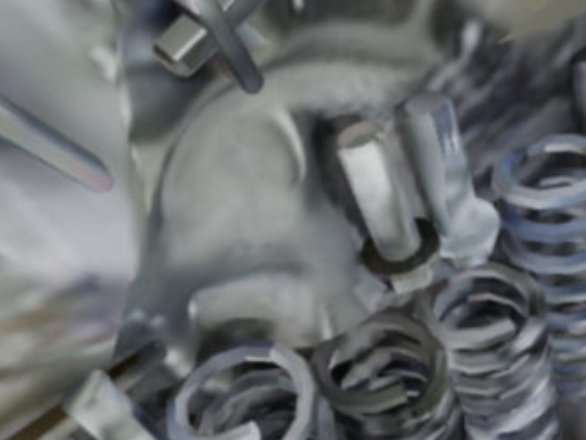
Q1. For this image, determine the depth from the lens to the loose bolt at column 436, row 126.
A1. 6.7 cm

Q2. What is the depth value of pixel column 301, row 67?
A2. 6.9 cm

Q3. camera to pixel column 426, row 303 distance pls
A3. 8.3 cm

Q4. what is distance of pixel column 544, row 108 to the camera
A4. 8.0 cm

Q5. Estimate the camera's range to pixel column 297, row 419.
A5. 6.7 cm

